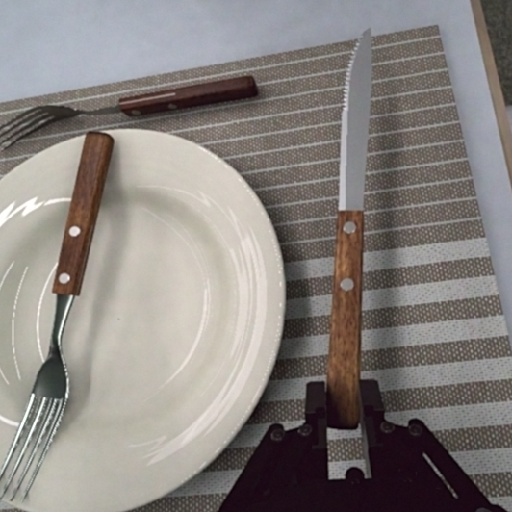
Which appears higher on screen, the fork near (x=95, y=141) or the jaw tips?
the fork near (x=95, y=141)

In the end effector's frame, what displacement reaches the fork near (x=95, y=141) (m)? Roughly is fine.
0.14 m left / 0.09 m up / 0.11 m forward

